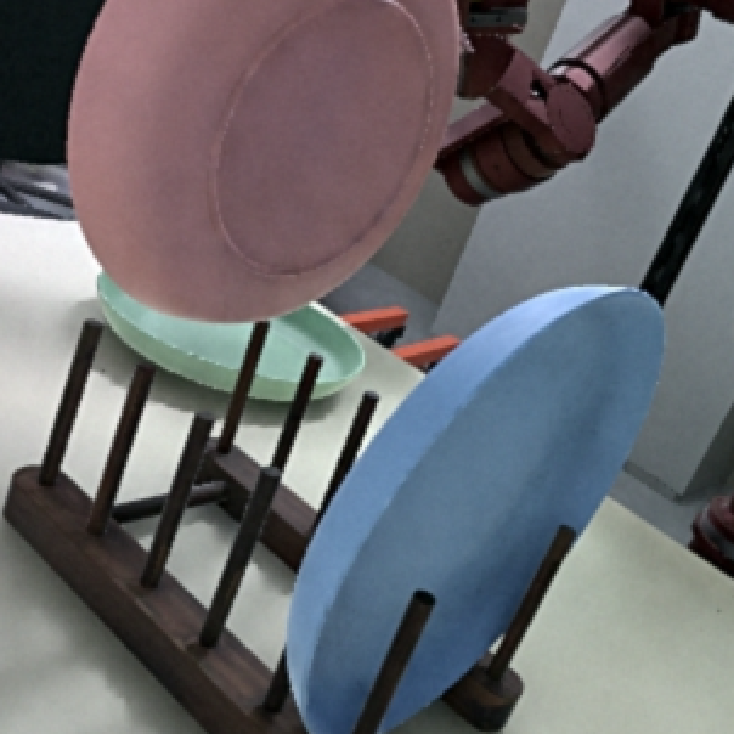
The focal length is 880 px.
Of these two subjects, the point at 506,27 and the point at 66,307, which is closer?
the point at 506,27

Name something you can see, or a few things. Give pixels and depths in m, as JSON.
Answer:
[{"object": "wooden dish rack", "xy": [98, 574], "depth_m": 0.362}, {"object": "pink plate", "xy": [241, 100], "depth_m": 0.314}]

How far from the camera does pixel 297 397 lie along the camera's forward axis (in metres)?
0.44

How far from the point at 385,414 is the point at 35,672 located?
36.1cm

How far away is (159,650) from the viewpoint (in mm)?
341

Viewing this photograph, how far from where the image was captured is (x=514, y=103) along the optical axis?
711mm

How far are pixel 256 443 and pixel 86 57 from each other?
0.958 feet

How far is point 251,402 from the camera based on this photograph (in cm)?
59.7

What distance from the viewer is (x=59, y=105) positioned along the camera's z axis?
1714 millimetres

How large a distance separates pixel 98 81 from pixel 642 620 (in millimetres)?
407

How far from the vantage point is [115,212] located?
0.32m

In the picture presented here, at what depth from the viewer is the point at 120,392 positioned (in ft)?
1.79

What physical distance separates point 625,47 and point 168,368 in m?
0.57

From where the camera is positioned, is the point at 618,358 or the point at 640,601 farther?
the point at 640,601

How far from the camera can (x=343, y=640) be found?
0.32 meters

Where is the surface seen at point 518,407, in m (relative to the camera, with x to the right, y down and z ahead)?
(0.057, 0.015, 0.328)

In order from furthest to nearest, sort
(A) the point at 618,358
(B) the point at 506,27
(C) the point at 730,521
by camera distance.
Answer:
(C) the point at 730,521 > (B) the point at 506,27 > (A) the point at 618,358

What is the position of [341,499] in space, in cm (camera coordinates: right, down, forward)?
(-0.7, 3.7, 24.8)
